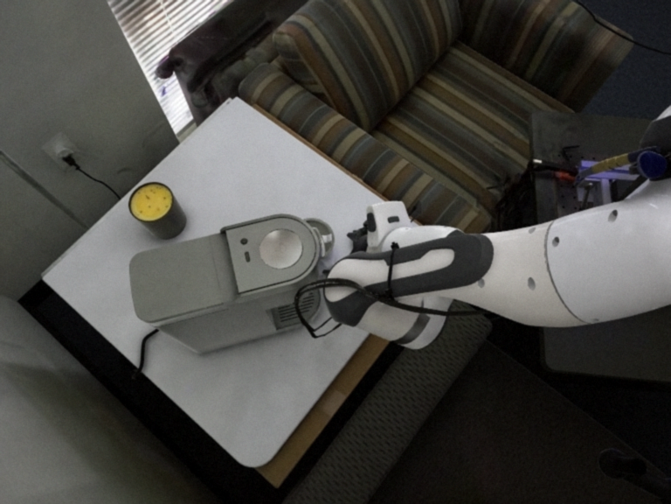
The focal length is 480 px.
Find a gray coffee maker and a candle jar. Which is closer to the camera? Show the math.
Gray coffee maker: pixel (264, 253), depth ≈ 69.2 cm
Candle jar: pixel (156, 208), depth ≈ 94.8 cm
Compare the depths: 69.2 < 94.8
Closer: gray coffee maker
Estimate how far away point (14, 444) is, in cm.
78.2
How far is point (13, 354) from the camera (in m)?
1.129
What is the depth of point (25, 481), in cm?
71.6
